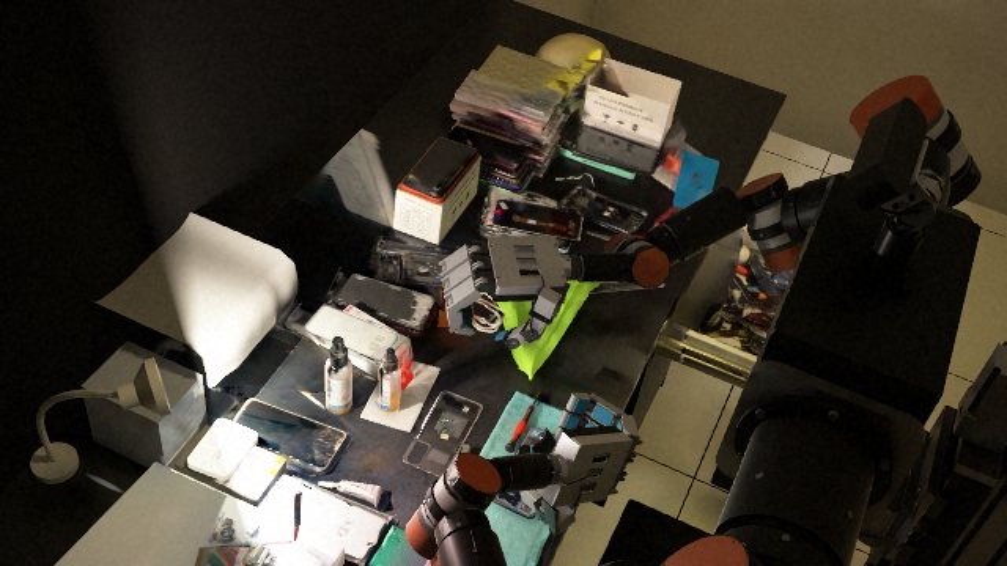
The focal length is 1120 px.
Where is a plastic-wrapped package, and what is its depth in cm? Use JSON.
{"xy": [518, 76], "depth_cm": 225.7}
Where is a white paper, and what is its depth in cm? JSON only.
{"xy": [403, 415], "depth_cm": 174.2}
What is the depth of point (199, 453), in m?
1.596
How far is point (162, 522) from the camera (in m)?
1.522
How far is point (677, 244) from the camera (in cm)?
183.7
